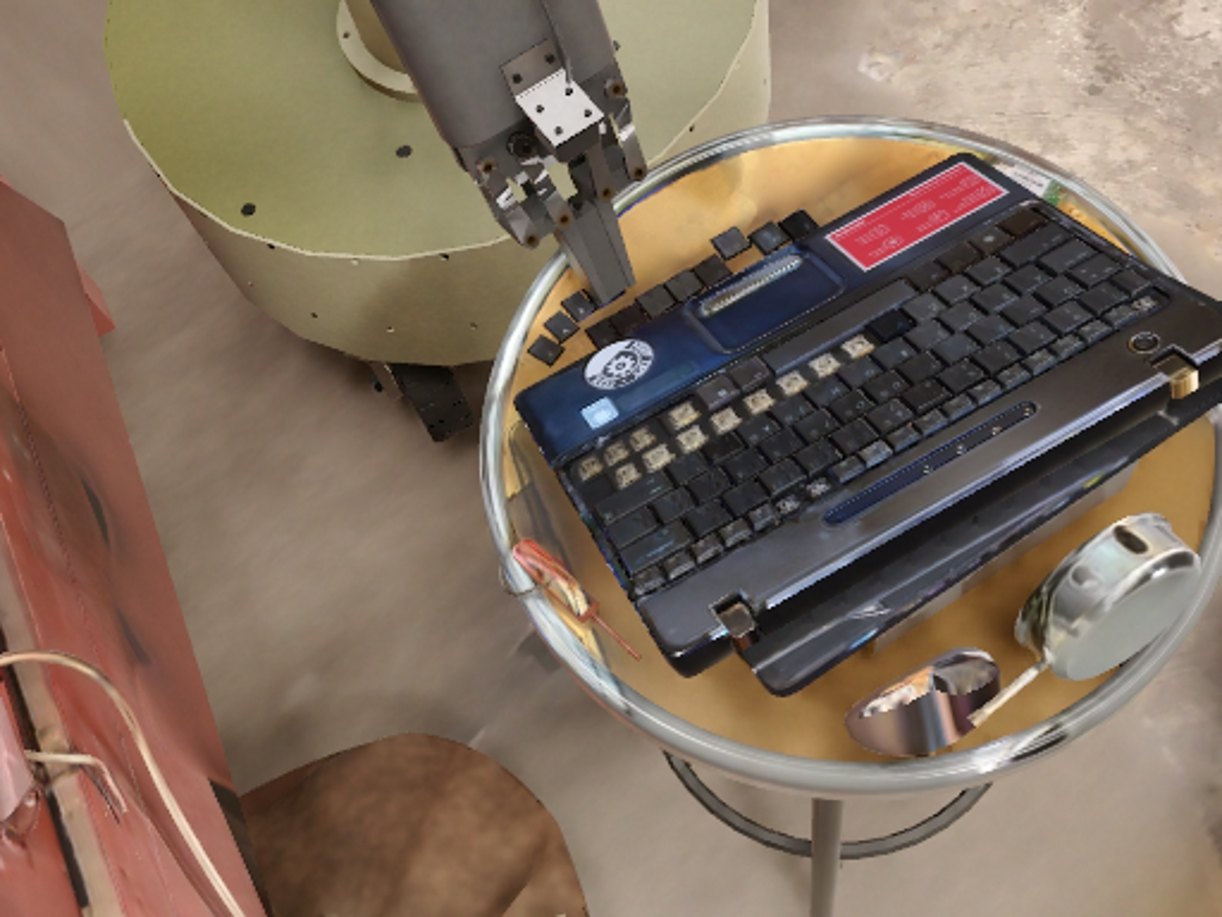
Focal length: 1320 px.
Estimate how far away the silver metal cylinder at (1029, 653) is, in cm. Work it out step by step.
Physical size ≈ 15.1 cm
Edges: (887, 754), (1185, 544)
Size in pixels = √((1185 − 887)² + (754 − 544)²) = 365 px
Depth = focal length × physical size ÷ size in pixels = 1320 × 15.1 ÷ 365 = 54.6 cm
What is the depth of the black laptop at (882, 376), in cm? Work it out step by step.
Physical size ≈ 28.0 cm
Edges: (594, 542), (1114, 243)
Size in pixels = √((1114 − 594)² + (542 − 243)²) = 600 px
Depth = focal length × physical size ÷ size in pixels = 1320 × 28.0 ÷ 600 = 61.6 cm
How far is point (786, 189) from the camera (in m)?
0.744
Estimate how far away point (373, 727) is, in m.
1.200
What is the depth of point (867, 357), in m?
0.617
